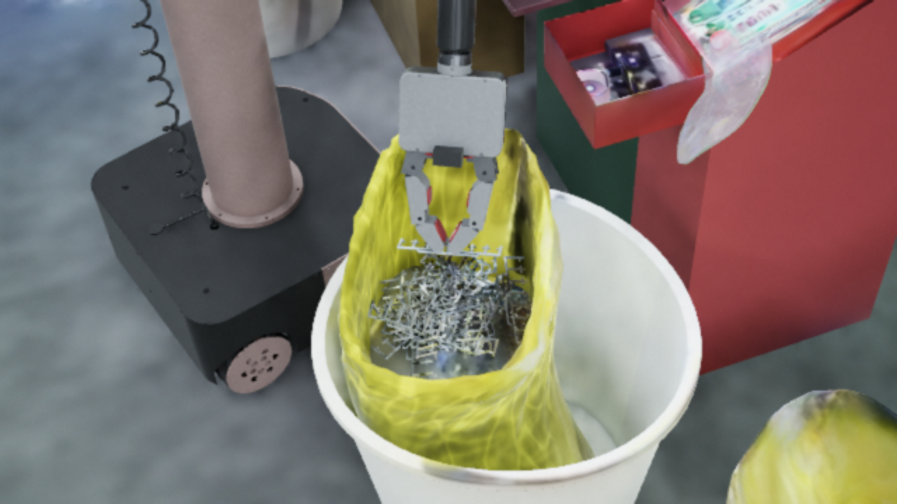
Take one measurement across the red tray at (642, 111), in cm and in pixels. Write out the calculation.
Physical span ≈ 21.6 cm
Opposite edges: (557, 88), (697, 49)
Apparent span = √((697 − 557)² + (88 − 49)²) = 145 px
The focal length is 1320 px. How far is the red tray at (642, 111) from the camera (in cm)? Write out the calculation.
Depth = focal length × physical span ÷ apparent span = 1320 × 21.6 ÷ 145 = 196.6 cm
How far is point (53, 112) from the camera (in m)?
3.019
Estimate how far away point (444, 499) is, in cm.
191.0
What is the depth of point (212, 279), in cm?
236.3
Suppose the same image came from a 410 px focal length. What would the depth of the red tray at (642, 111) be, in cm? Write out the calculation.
Depth = focal length × physical span ÷ apparent span = 410 × 21.6 ÷ 145 = 61.1 cm
